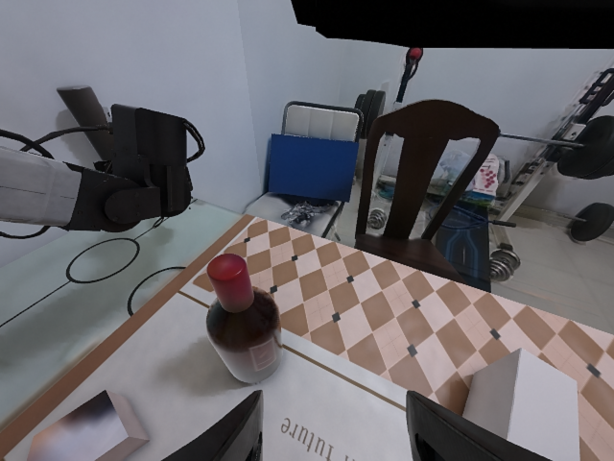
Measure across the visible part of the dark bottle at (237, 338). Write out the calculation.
True span: about 6.7 cm
Edge pixels: (214, 346), (280, 326)
Span in pixels = sqrt((280 - 214)^2 + (346 - 326)^2) = 69 px
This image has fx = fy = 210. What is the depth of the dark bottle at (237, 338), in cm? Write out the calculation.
Depth = focal length * true span / span in pixels = 210 * 6.7 / 69 = 20.4 cm
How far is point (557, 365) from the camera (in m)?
0.313
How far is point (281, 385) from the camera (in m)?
0.285
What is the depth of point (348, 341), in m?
0.329
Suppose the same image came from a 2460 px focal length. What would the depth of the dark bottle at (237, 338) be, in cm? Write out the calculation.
Depth = focal length * true span / span in pixels = 2460 * 6.7 / 69 = 238.9 cm
